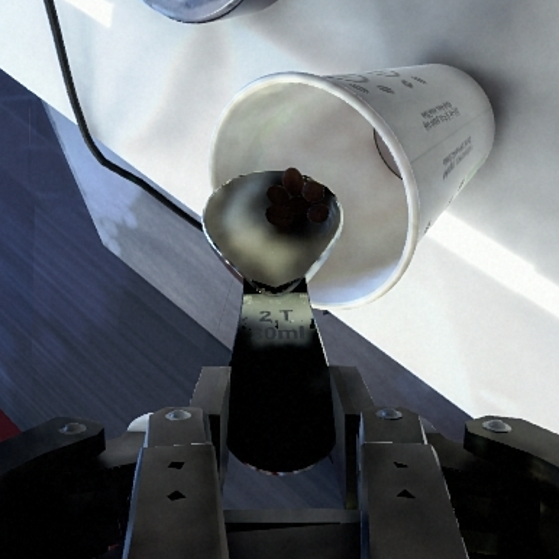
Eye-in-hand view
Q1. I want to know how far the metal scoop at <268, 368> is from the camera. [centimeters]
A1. 17 cm

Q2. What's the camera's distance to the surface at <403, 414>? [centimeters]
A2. 12 cm

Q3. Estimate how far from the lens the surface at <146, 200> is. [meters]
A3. 1.85 m

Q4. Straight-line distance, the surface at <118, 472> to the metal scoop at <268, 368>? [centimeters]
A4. 6 cm

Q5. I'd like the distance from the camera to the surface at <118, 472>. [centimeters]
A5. 11 cm

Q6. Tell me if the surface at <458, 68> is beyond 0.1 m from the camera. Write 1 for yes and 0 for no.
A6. 1

